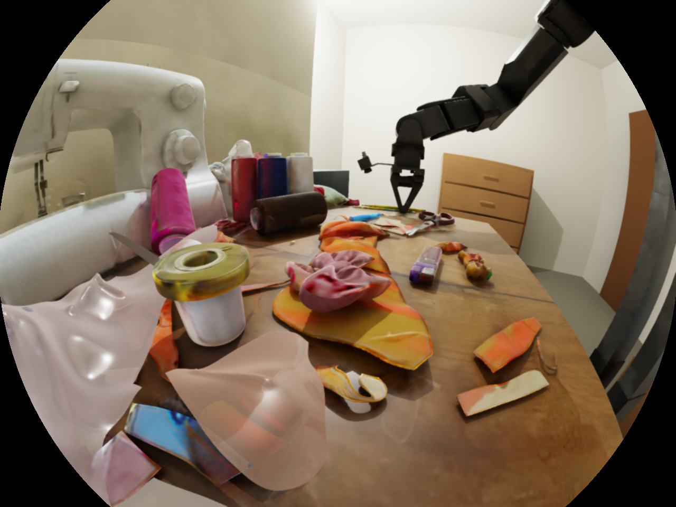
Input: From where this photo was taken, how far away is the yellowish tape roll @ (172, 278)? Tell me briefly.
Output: 92 millimetres.
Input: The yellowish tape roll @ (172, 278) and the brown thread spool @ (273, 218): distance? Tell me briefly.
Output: Roughly 206 millimetres.
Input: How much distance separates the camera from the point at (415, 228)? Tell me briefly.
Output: Somewhere near 343 millimetres.
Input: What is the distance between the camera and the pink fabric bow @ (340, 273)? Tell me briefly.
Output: I'd estimate 155 millimetres.
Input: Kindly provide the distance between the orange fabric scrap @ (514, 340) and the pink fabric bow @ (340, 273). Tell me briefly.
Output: Estimated: 127 millimetres.
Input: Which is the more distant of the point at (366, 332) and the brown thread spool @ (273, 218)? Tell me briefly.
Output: The brown thread spool @ (273, 218) sits farther back.
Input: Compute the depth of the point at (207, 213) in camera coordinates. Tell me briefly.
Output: Roughly 338 millimetres.
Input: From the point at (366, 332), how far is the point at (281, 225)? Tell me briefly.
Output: It comes to 219 millimetres.
